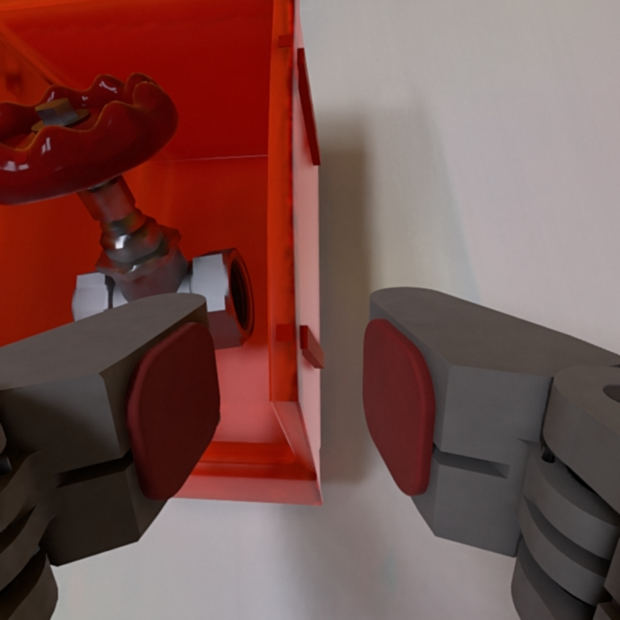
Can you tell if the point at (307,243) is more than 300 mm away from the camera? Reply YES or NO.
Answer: NO
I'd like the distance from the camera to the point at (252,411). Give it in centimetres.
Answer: Maybe 16 cm.
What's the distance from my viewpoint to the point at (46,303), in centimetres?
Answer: Maybe 15 cm.
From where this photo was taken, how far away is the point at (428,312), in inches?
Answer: Around 3 in.
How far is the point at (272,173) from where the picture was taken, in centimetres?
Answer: Looks like 10 cm.
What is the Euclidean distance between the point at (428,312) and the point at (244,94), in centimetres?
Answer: About 13 cm.
